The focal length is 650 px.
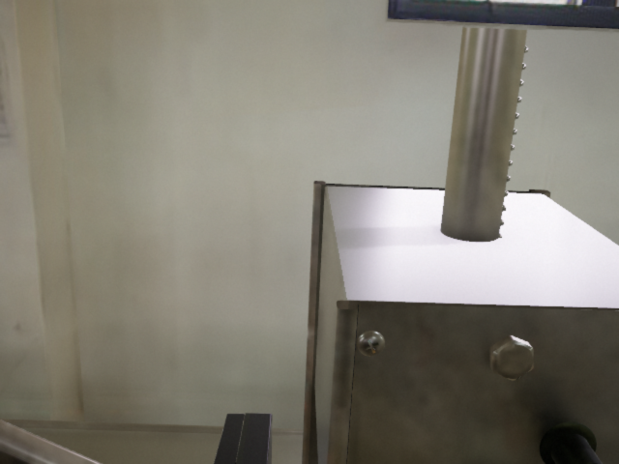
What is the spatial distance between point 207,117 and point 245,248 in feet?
1.43

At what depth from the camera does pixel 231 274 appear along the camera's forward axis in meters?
2.13

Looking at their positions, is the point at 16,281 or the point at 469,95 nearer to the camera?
the point at 469,95

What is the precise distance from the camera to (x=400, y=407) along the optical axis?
0.21 metres

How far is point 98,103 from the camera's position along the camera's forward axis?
1966 millimetres

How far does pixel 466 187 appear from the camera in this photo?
0.850ft

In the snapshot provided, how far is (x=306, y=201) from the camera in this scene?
206.0 cm

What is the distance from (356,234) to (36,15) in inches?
69.85

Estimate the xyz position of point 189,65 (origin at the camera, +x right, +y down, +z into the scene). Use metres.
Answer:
(-0.358, -0.496, 1.933)

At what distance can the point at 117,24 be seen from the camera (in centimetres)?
189.7

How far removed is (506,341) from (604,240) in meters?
0.10

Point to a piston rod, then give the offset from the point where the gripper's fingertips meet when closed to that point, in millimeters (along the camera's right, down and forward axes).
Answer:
(496, 74), offset (85, -113, 84)

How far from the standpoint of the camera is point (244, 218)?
2076 mm

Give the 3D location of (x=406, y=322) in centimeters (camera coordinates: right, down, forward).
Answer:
(3.0, 2.8, 20.1)

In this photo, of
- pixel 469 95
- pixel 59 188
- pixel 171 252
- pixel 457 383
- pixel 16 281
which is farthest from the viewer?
pixel 171 252

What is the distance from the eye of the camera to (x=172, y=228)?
2085 millimetres

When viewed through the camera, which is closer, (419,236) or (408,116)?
(419,236)

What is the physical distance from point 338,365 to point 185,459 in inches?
47.80
